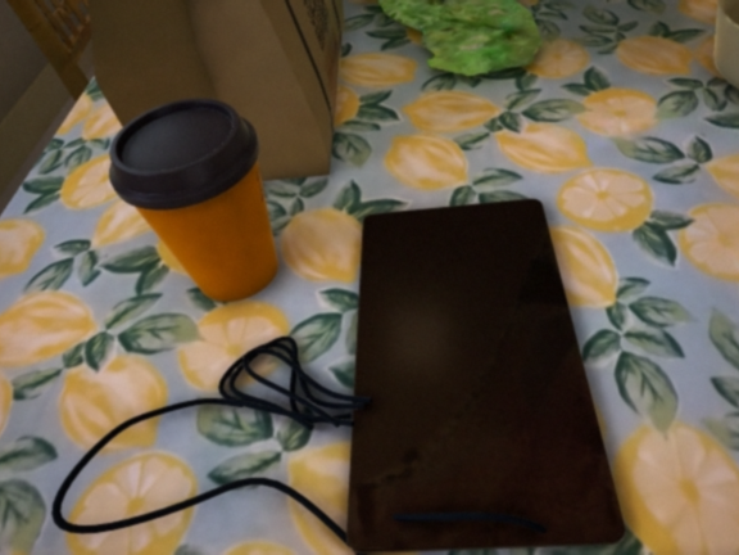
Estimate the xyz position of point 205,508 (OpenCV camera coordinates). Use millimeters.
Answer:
(-94, 133, 347)

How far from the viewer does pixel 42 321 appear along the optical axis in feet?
1.521

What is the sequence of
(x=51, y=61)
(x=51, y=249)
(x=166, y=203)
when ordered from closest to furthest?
(x=166, y=203) < (x=51, y=249) < (x=51, y=61)

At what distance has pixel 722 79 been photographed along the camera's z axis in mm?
538

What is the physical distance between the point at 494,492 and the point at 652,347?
14.5cm

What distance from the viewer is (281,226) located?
493 mm

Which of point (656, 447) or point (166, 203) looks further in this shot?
point (166, 203)

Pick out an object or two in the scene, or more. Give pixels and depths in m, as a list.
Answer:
- dark tablet (493, 431): 0.339 m
- black cable (57, 509): 0.308 m
- orange coffee cup (223, 208): 0.377 m

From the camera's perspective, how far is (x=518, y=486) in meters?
0.316

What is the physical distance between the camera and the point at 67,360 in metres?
0.435

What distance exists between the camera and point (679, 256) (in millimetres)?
409

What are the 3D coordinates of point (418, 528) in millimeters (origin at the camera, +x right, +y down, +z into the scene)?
(27, 134, 311)

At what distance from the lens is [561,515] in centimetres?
30.2

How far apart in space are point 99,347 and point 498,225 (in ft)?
1.011

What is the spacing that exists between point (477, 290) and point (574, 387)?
3.78 inches

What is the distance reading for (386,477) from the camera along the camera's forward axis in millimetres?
332

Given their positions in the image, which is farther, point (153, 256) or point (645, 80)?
point (645, 80)

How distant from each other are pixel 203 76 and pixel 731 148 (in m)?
0.447
